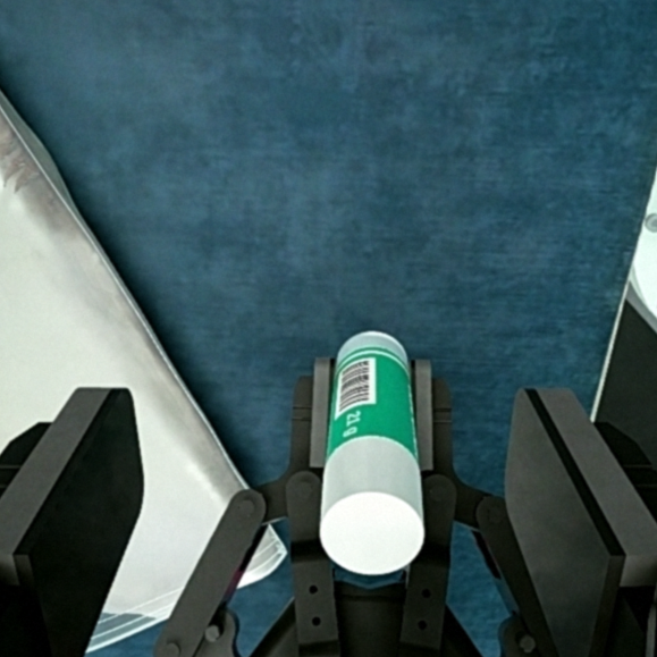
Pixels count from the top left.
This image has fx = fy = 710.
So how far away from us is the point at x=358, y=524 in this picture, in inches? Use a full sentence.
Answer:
From where the picture was taken, the point at x=358, y=524 is about 6.7 in away.
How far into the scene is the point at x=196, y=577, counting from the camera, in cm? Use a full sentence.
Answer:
The point at x=196, y=577 has a depth from the camera of 22.0 cm.
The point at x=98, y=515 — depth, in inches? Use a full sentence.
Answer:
The point at x=98, y=515 has a depth from the camera of 3.6 in.
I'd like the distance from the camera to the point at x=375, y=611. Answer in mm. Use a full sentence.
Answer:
Looking through the camera, the point at x=375, y=611 is about 216 mm away.
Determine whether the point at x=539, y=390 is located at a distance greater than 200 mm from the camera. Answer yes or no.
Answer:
No
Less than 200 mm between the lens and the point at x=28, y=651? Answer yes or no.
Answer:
Yes
